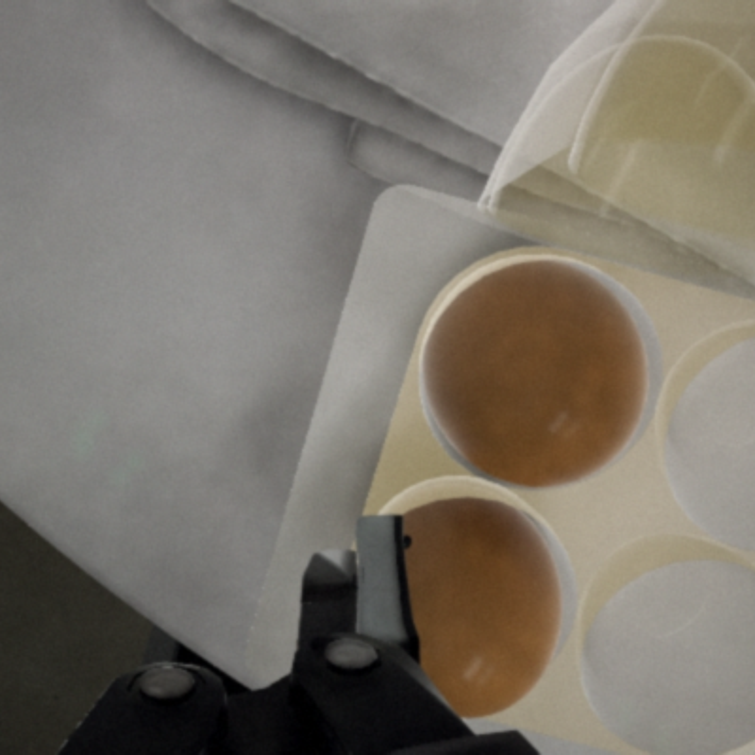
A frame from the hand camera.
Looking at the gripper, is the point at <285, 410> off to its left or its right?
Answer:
Left
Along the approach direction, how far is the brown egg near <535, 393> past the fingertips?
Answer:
Roughly 38 mm
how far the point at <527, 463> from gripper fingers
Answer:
Roughly 40 mm
